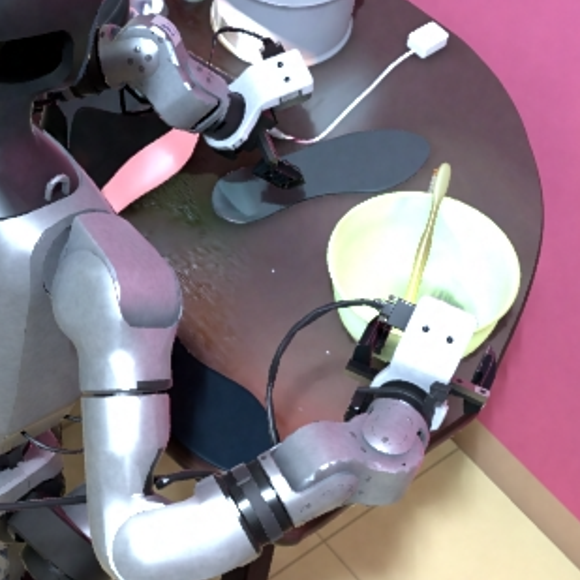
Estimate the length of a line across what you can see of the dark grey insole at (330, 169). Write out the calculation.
Real size ≈ 25.8 cm
Endpoints: (212, 197), (429, 147)
Size in pixels = √((429 − 212)² + (197 − 147)²) = 223 px
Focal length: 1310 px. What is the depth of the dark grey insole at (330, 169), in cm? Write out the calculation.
Depth = focal length × real size ÷ size in pixels = 1310 × 25.8 ÷ 223 = 151.6 cm
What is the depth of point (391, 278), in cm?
138.0
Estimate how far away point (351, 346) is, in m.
1.341
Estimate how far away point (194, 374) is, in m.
1.316
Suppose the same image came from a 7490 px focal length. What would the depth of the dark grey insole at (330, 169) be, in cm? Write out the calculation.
Depth = focal length × real size ÷ size in pixels = 7490 × 25.8 ÷ 223 = 866.6 cm
